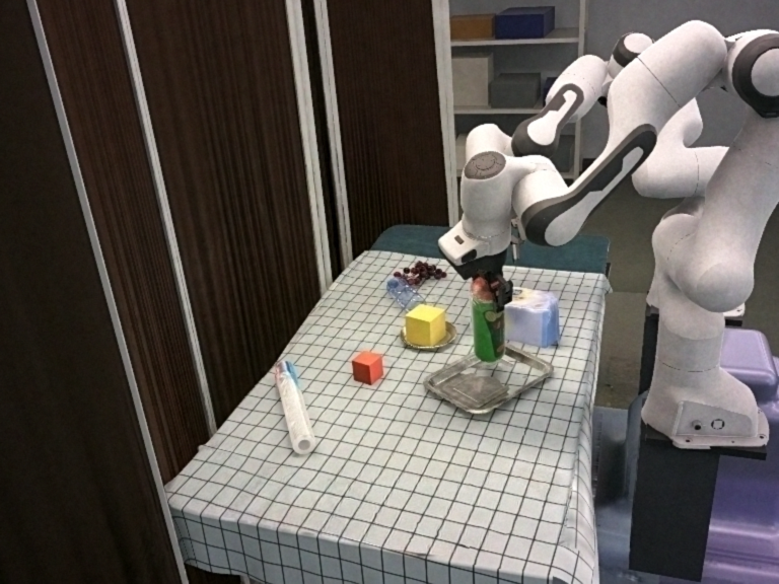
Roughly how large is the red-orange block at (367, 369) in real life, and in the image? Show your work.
Physical span ≈ 7.5 cm
Opposite edges: (367, 350), (367, 384)
Span in pixels = 384 - 350 = 34 px
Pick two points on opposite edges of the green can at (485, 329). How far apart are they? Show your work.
Physical span ≈ 6.6 cm
Opposite edges: (472, 329), (504, 329)
Span in pixels = 504 - 472 = 32 px
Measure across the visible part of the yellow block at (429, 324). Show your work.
Physical span ≈ 9.5 cm
Opposite edges: (405, 326), (445, 324)
Span in pixels = √((445 - 405)² + (326 - 324)²) = 40 px
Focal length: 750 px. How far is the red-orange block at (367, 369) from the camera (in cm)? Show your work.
Depth = focal length × physical span / span in pixels = 750 × 7.5 / 34 = 165.4 cm
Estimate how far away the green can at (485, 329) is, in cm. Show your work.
Depth = focal length × physical span / span in pixels = 750 × 6.6 / 32 = 154.7 cm
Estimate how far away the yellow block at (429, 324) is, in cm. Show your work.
Depth = focal length × physical span / span in pixels = 750 × 9.5 / 40 = 178.1 cm
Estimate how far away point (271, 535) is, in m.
1.28
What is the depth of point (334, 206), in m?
2.52
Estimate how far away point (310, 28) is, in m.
2.29
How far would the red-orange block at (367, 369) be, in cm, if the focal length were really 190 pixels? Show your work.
Depth = focal length × physical span / span in pixels = 190 × 7.5 / 34 = 41.9 cm
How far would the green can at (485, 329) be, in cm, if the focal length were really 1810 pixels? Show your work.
Depth = focal length × physical span / span in pixels = 1810 × 6.6 / 32 = 373.3 cm
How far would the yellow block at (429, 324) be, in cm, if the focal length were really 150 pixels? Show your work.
Depth = focal length × physical span / span in pixels = 150 × 9.5 / 40 = 35.6 cm
